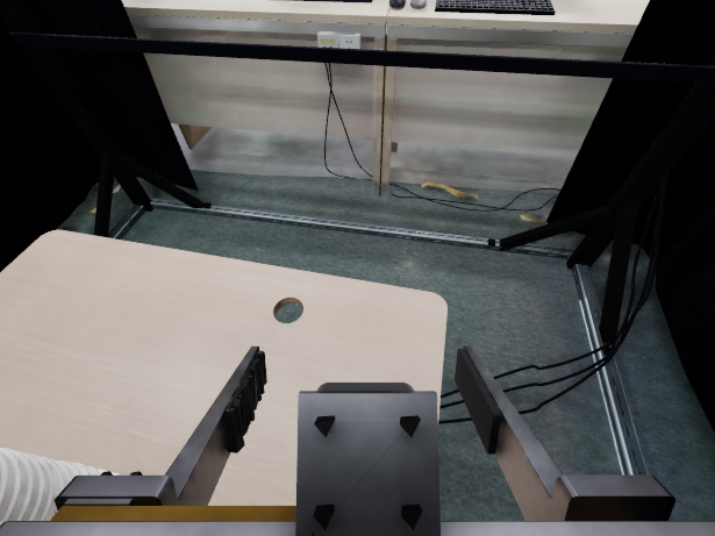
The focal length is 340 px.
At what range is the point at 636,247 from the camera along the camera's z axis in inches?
62.92

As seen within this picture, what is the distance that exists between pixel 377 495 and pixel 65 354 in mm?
639

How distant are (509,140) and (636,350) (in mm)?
972

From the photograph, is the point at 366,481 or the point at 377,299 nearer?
the point at 366,481

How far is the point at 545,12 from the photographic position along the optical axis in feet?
3.856

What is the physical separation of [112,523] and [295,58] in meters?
1.192

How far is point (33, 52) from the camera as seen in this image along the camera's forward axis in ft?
4.069

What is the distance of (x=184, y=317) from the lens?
21.59 inches

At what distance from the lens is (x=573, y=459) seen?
106.4 cm

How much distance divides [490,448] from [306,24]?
1.537 meters

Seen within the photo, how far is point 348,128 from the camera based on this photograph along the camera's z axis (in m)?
1.595

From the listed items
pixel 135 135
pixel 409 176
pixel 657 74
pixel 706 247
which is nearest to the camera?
pixel 657 74

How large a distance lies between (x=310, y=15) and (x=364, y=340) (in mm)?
1288

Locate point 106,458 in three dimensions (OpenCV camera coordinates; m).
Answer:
(-0.313, 0.238, 0.423)

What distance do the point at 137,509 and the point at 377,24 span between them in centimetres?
150.1

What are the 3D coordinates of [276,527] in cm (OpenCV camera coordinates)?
(-1.8, 5.7, 7.4)

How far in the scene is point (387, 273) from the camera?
1.534 m

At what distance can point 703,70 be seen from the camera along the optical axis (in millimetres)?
875

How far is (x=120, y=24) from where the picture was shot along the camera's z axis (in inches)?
45.23

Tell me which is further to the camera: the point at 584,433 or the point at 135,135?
the point at 135,135

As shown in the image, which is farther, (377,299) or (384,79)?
(384,79)

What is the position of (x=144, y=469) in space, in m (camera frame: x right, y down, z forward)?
(-0.260, 0.246, 0.415)

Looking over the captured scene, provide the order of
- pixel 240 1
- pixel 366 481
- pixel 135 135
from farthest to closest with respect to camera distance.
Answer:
1. pixel 135 135
2. pixel 240 1
3. pixel 366 481
